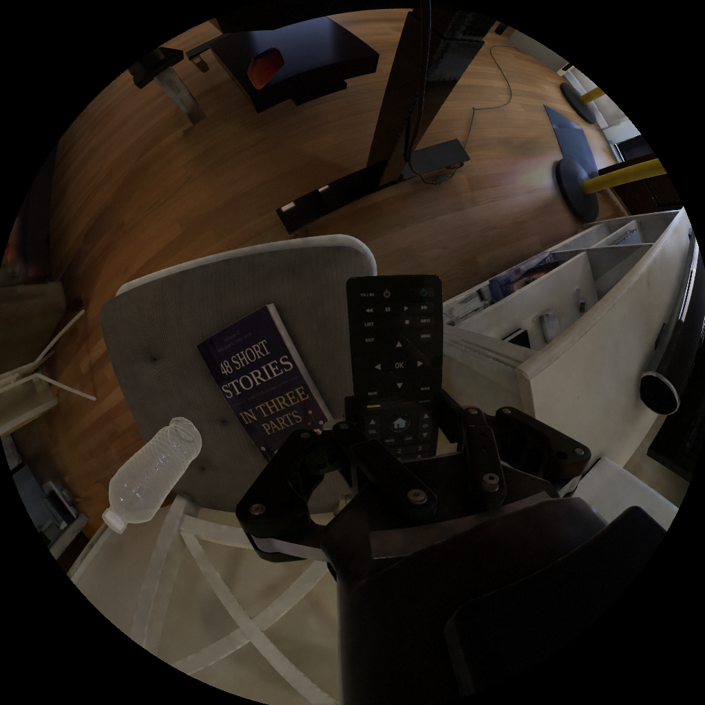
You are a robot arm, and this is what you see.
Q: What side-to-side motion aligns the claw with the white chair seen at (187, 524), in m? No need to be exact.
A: That's 0.31 metres left.
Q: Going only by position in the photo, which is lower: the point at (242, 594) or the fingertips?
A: The point at (242, 594) is lower in the photo.
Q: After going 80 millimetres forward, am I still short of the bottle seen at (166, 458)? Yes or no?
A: No
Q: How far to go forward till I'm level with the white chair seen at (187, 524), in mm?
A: Close to 75 millimetres.
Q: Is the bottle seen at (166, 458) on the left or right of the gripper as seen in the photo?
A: I'm going with left.
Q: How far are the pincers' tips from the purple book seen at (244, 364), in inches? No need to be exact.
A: 7 inches in a straight line.
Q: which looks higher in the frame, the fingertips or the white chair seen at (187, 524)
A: In the frame, the fingertips appear higher than the white chair seen at (187, 524).
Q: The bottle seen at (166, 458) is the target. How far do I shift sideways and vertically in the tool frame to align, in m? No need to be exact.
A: Move 0.25 metres left and 0.10 metres down.
